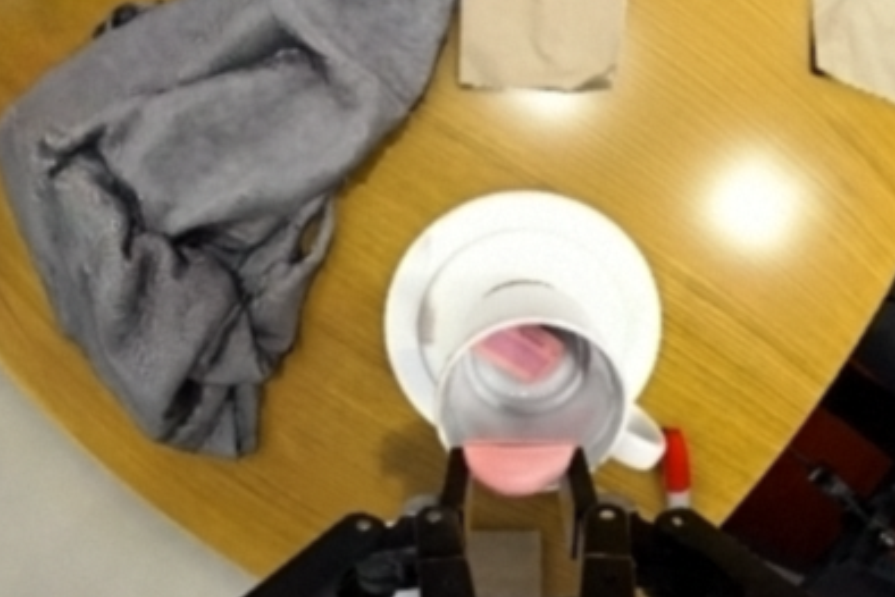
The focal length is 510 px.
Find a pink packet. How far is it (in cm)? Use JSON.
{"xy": [514, 475], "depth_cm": 14.8}
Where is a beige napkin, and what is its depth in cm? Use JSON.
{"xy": [893, 51], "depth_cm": 29.1}
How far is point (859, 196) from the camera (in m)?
0.318
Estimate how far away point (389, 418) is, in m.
0.359
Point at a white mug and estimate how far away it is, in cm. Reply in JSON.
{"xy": [600, 418], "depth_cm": 24.7}
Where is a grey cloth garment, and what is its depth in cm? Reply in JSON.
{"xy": [239, 85], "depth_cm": 25.8}
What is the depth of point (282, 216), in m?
0.304
